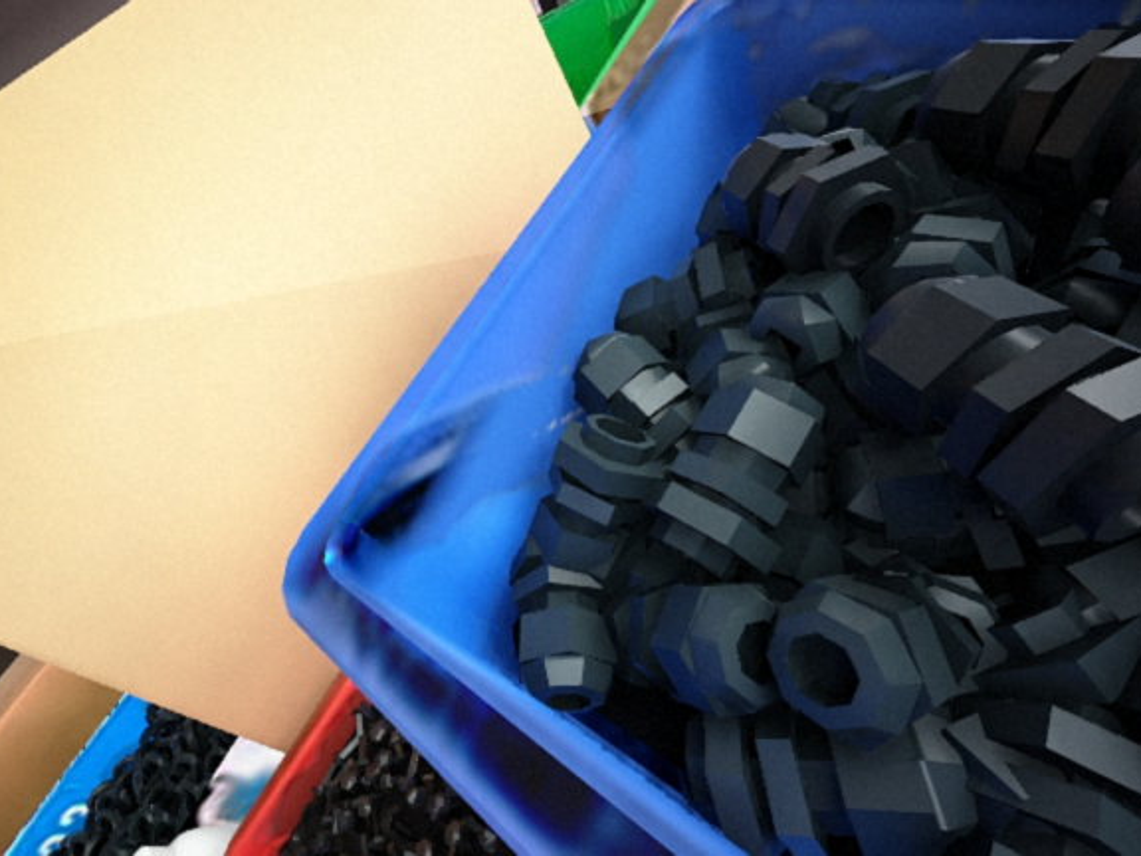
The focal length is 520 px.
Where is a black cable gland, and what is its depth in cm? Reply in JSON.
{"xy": [1102, 96], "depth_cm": 7.1}
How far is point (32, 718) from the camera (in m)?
0.48
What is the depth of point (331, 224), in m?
0.18
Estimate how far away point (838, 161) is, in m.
0.09
